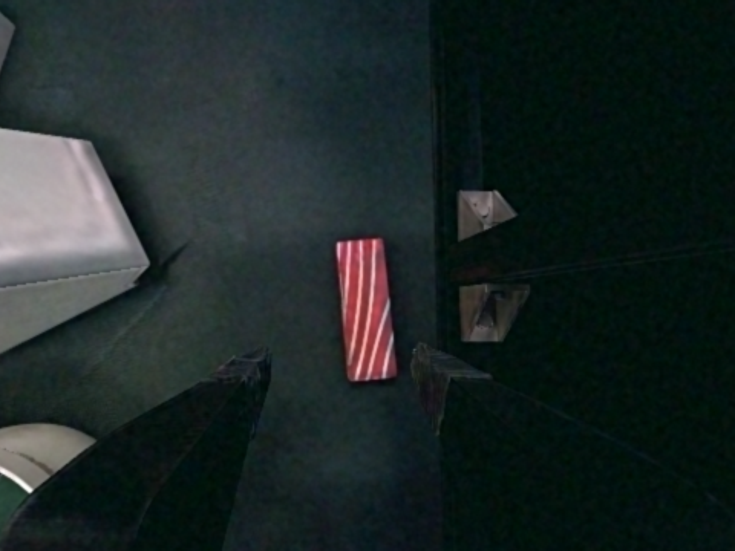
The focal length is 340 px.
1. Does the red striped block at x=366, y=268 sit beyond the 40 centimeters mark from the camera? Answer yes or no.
no
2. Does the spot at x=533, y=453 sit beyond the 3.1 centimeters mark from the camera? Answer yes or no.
yes
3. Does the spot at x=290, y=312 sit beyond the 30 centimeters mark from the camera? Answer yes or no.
no
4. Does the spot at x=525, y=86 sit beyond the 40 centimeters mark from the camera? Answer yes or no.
no
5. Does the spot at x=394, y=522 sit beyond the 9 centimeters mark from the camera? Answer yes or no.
yes
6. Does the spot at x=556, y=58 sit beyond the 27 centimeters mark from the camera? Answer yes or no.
no
